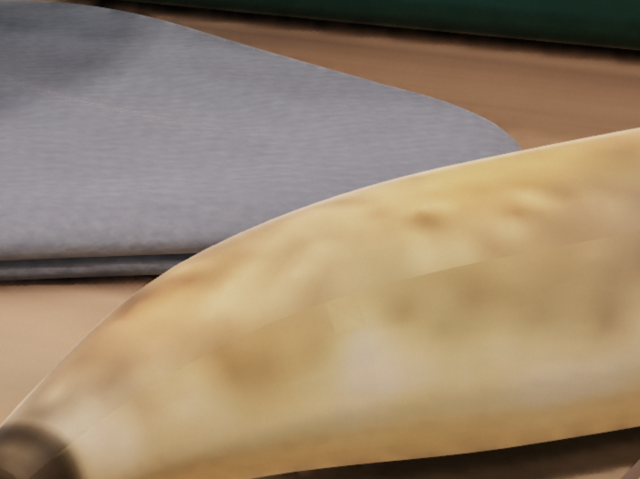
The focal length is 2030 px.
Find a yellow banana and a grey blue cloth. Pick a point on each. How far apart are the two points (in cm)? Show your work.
Yellow banana: at (579, 326), depth ≈ 22.7 cm
Grey blue cloth: at (103, 153), depth ≈ 31.9 cm
Gap in the image plane ≈ 6.0 cm
Depth gap = 31.9 - 22.7 = 9.2 cm
Distance = √(gap in the image plane² + depth gap²) = √(6.0² + 9.2²) = 11.0 cm
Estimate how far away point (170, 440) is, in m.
0.213
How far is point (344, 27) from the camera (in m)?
0.408
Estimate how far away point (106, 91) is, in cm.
34.9
